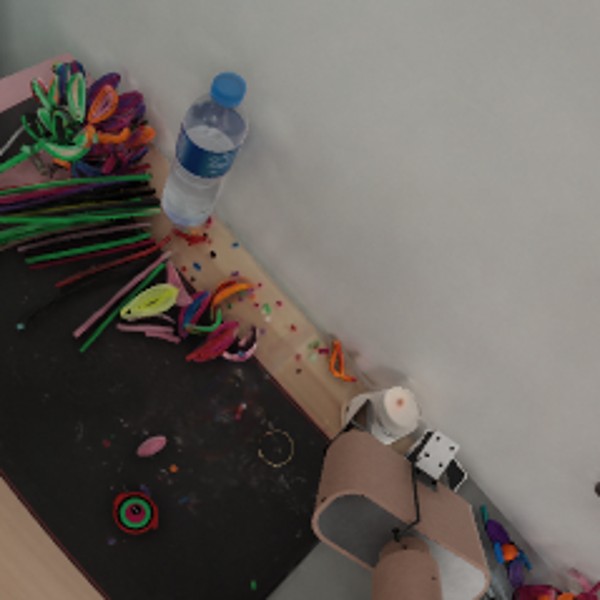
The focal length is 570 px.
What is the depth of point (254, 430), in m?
0.59
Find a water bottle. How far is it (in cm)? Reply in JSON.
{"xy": [197, 169], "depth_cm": 56.3}
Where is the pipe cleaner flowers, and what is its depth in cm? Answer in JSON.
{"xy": [56, 126], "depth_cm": 59.9}
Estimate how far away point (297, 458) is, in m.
0.59
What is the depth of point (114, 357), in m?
0.59
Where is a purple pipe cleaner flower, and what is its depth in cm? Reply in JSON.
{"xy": [134, 126], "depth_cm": 68.6}
